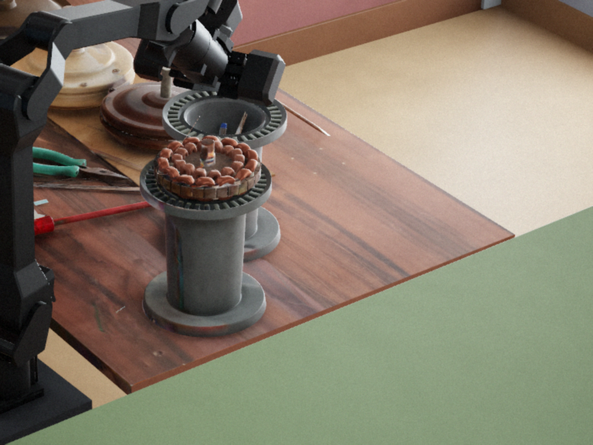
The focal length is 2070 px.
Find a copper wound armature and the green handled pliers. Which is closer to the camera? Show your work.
Copper wound armature: at (228, 167), depth ≈ 242.5 cm
Green handled pliers: at (79, 164), depth ≈ 282.8 cm
Comparison: 242.5 < 282.8
Answer: copper wound armature
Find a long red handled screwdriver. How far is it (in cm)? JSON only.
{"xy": [45, 222], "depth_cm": 267.0}
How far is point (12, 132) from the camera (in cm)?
219.0
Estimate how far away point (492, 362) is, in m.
1.932
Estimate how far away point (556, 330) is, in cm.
198.6
